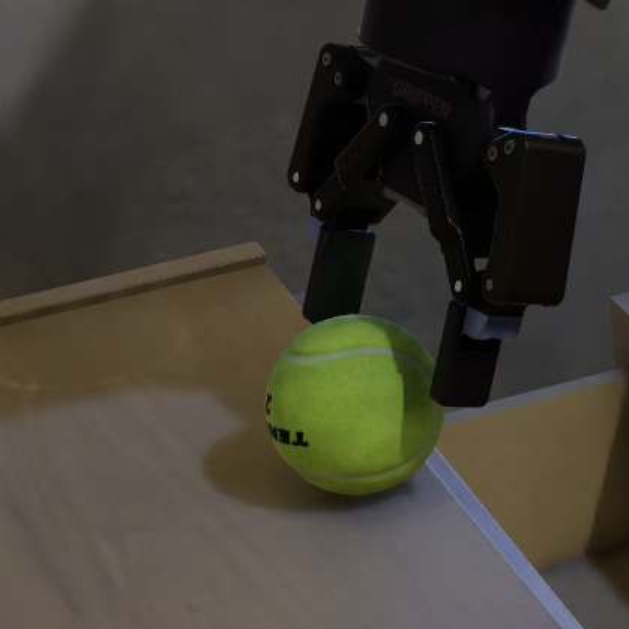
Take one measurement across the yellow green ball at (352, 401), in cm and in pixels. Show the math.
Physical size: about 6.6 cm
Opposite edges: (333, 317), (374, 492)
Apparent size = sqrt((374 - 333)^2 + (492 - 317)^2) = 180 px
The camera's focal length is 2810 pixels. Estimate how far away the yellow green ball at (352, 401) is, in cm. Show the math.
Depth = focal length * physical size / apparent size = 2810 * 6.6 / 180 = 103.0 cm
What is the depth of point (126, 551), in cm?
102.7
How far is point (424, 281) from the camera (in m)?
1.395
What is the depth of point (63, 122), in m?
1.303
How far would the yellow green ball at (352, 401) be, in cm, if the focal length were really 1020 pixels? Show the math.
Depth = focal length * physical size / apparent size = 1020 * 6.6 / 180 = 37.4 cm
